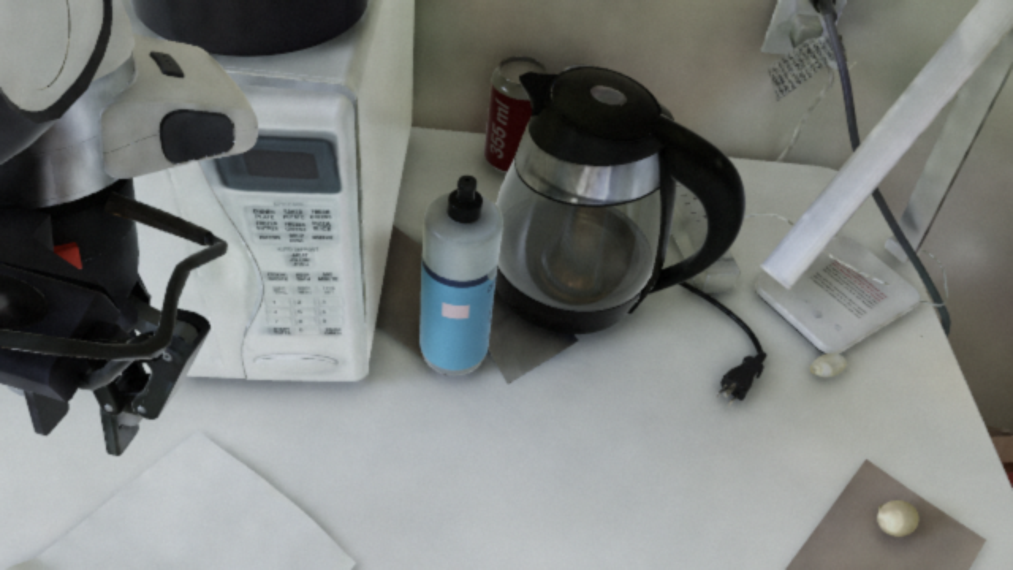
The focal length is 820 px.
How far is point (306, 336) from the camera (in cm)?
66.2
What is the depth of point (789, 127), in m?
0.997
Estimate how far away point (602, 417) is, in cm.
74.0
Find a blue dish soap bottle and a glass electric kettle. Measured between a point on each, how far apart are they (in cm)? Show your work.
Blue dish soap bottle: at (450, 274), depth ≈ 64.4 cm
Glass electric kettle: at (595, 130), depth ≈ 66.0 cm
Difference across the image ≈ 16.4 cm
Depth difference = 66.0 − 64.4 = 1.6 cm
Straight-line distance = √(difference across the image² + depth difference²) = √(16.4² + 1.6²) = 16.5 cm
